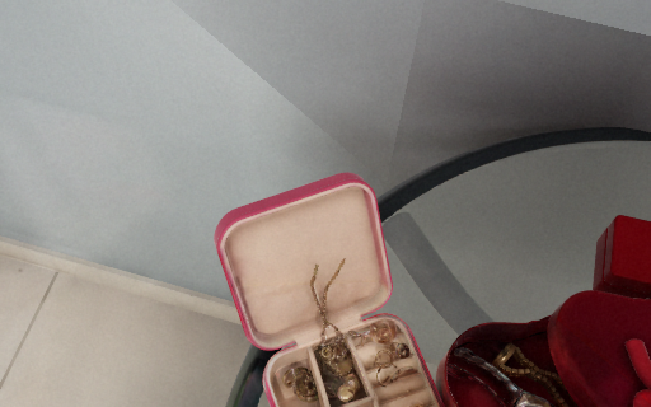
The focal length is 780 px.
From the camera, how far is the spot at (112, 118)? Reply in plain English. 91.9cm.
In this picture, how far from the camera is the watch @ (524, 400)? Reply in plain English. I'd estimate 53.9cm.
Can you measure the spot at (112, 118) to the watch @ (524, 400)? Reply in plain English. 59.1cm or so.
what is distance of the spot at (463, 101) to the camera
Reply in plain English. Somewhere near 71.1cm.
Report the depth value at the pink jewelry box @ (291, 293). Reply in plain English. I'd estimate 55.2cm.
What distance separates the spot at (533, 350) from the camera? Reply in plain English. The camera is 57.6cm from the spot at (533, 350).
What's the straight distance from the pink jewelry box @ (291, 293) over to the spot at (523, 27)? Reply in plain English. 27.7cm or so.
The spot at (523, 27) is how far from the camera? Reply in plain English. I'd estimate 61.4cm.
